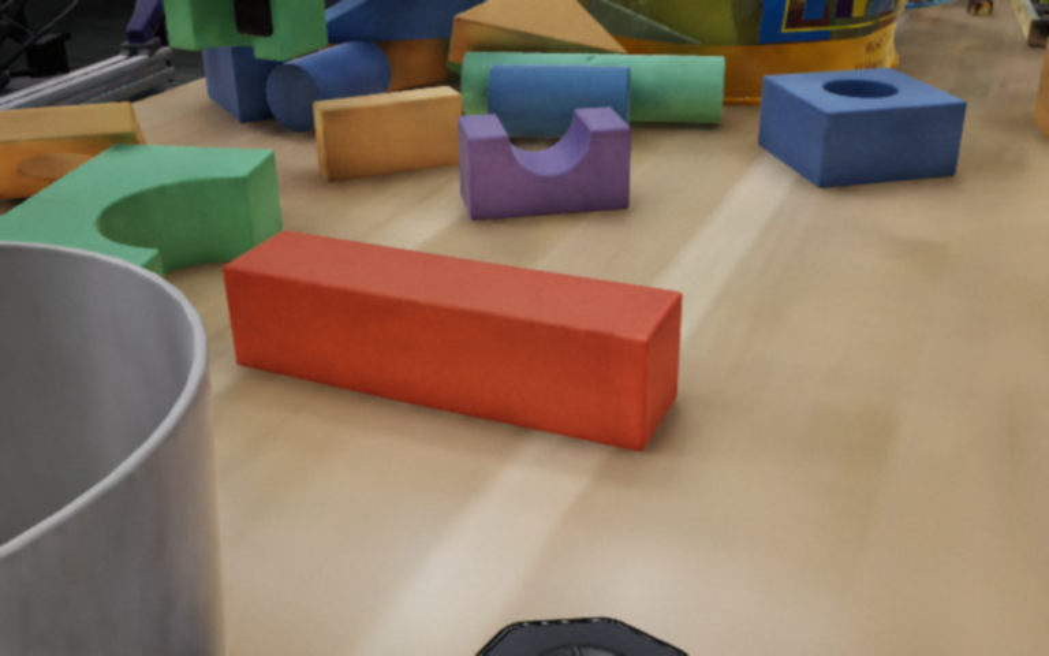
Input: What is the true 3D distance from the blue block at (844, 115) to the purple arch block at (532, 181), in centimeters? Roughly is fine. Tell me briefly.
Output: Around 16 centimetres.
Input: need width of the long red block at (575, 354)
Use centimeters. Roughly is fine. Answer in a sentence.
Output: I'd estimate 5 centimetres.
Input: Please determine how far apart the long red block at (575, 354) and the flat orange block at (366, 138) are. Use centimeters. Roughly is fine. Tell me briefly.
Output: 27 centimetres
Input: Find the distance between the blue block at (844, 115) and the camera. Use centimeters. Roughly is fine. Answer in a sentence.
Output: It's about 53 centimetres away.
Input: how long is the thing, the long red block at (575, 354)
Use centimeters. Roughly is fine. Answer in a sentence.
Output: My estimate is 15 centimetres.
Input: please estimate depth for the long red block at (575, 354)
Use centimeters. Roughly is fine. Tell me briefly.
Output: 33 centimetres from the camera.
